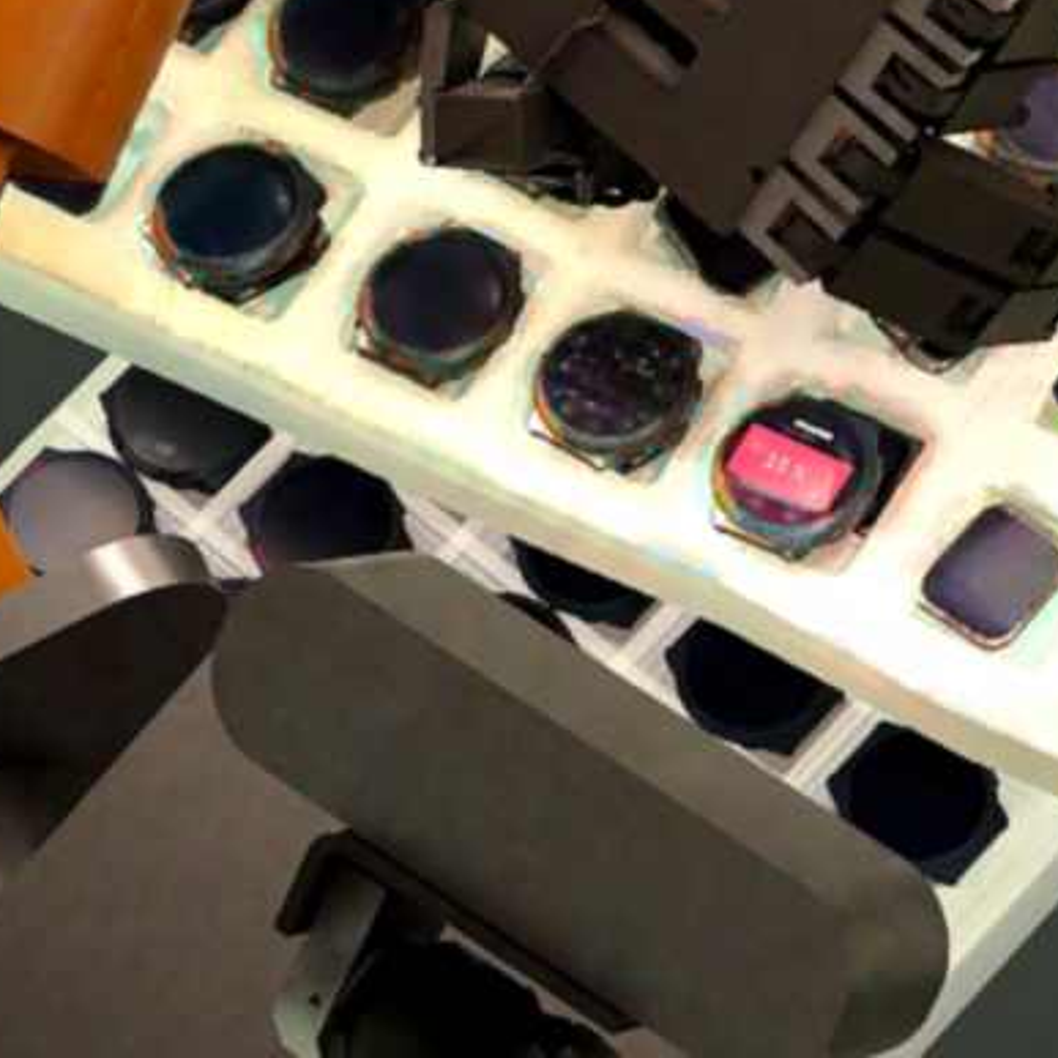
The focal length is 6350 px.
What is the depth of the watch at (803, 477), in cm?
211.7
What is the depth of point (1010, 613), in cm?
201.7
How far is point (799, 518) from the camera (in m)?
2.03
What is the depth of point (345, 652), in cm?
127.3
